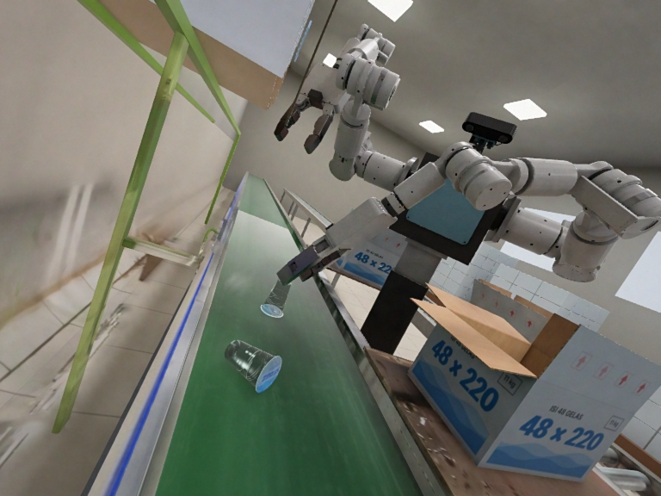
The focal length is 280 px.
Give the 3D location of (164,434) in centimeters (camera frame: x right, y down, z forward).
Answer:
(-18.6, 20.9, 31.4)

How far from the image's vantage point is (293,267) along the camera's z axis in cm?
63.0

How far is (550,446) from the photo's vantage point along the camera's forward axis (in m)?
0.48

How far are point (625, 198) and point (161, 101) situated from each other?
974 mm

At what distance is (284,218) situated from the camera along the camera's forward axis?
7.423 feet

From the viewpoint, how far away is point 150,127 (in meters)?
0.64

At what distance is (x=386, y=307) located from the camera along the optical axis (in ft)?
3.27

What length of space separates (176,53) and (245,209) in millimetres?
1371

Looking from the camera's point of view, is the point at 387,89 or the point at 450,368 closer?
the point at 450,368

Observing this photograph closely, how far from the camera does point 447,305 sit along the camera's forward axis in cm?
63.8

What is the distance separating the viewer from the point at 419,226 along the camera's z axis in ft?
3.09

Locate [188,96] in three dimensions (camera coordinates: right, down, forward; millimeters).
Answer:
(-933, -990, 1835)

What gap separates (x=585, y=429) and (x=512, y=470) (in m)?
0.16

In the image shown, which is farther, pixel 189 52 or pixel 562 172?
pixel 189 52

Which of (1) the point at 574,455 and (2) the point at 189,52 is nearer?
(1) the point at 574,455

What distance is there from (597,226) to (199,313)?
2.897 ft

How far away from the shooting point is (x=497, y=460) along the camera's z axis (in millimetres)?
453
